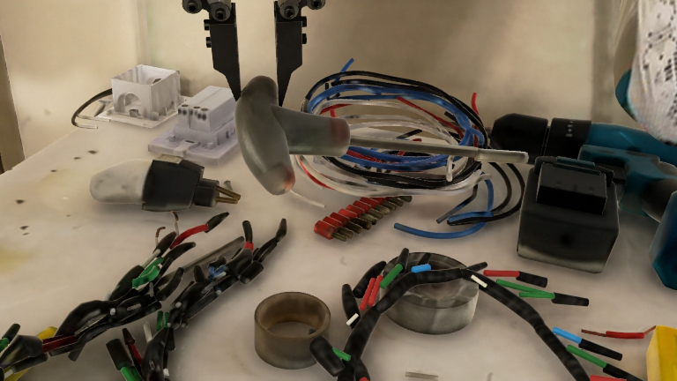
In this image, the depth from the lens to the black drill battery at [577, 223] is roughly 0.480 metres.
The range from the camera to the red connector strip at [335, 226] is 0.517 metres.
